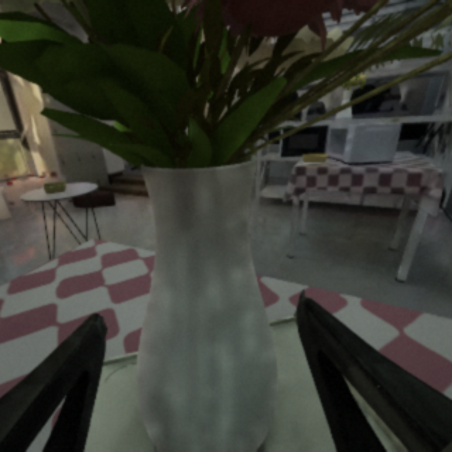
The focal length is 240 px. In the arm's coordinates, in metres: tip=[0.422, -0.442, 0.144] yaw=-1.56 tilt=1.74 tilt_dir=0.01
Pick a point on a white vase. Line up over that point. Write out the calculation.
White vase: at (230, 352)
Going straight down, the gripper lands at: (209, 433)
Offset right in the picture ≈ 0.013 m
Offset up in the picture ≈ 0.012 m
Picture right, in the arm's axes = (cos(yaw), sin(yaw)) = (cos(-1.56), sin(-1.56)) = (0.011, -1.000)
Picture up, in the arm's axes = (-sin(yaw), cos(yaw)) = (1.000, 0.011)
Move = offset right * picture right + offset up * picture up = 0.013 * (0.011, -1.000) + 0.012 * (1.000, 0.011) = (0.012, -0.013) m
Goal = tip + move = (0.422, -0.442) + (0.012, -0.013) = (0.434, -0.455) m
Distance to move = sqrt(0.012^2 + (-0.013)^2) = 0.018 m
Lined up before moving (within 0.02 m)? 0.018 < 0.02, so yes
